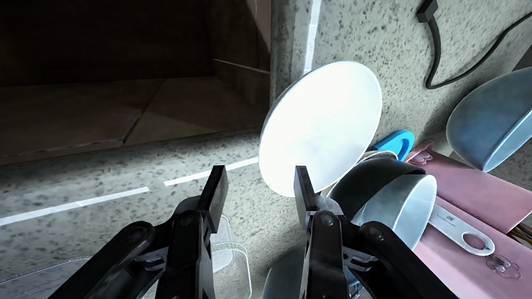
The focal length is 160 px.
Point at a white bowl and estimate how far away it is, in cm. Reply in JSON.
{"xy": [322, 102], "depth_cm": 17.3}
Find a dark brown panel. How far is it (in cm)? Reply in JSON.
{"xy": [240, 38], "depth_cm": 35.1}
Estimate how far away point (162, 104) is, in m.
0.379
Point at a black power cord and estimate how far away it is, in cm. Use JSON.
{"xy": [427, 12], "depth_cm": 18.0}
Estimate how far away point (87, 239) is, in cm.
16.1
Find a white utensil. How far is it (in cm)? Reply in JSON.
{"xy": [456, 225], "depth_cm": 26.2}
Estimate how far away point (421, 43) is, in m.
0.212
